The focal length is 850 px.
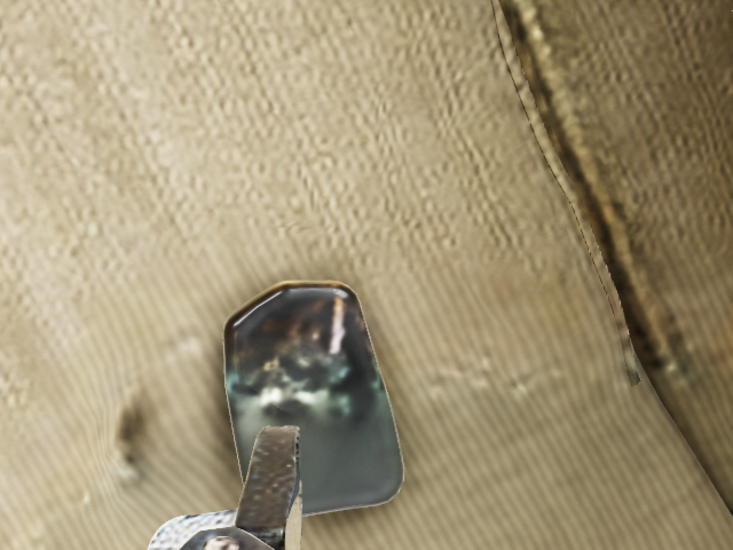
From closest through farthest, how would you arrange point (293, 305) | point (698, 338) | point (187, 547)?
point (187, 547) < point (293, 305) < point (698, 338)

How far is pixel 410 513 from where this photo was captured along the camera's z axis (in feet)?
0.975

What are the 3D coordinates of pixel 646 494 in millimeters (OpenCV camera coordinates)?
(99, 78, 302)

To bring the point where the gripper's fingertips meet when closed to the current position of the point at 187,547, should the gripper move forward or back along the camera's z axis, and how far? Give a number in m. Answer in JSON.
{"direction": "back", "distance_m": 0.060}

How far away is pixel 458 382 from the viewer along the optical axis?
292 millimetres

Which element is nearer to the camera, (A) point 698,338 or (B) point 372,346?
(B) point 372,346

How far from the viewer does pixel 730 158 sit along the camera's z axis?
0.942 ft

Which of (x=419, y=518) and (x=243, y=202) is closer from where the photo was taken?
(x=243, y=202)

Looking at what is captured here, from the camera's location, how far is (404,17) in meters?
0.275

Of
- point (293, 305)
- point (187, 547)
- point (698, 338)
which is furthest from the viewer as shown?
point (698, 338)

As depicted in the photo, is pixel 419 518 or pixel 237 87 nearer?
pixel 237 87

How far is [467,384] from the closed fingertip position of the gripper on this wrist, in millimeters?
126

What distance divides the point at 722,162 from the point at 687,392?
3.19 inches

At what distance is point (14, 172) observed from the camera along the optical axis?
26.4 centimetres

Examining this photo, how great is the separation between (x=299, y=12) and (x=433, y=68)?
4.7 cm

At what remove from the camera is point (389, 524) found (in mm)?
297

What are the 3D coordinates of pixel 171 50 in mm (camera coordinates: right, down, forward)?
(-61, -69, 264)

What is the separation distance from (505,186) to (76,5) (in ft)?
0.481

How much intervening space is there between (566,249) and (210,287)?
0.120m

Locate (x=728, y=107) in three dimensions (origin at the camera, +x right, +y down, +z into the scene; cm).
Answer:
(12.1, -5.6, 28.4)

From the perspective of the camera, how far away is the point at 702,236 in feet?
0.954

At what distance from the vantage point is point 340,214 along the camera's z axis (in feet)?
0.920

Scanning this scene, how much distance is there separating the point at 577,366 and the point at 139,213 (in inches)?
6.12

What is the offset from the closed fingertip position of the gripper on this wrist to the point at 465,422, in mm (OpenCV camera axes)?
(4, 18, 127)

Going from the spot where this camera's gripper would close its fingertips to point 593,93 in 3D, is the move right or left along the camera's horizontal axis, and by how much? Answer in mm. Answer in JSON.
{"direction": "right", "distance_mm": 44}

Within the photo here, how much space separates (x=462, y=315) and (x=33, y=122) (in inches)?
5.92

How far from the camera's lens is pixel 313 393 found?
0.881ft
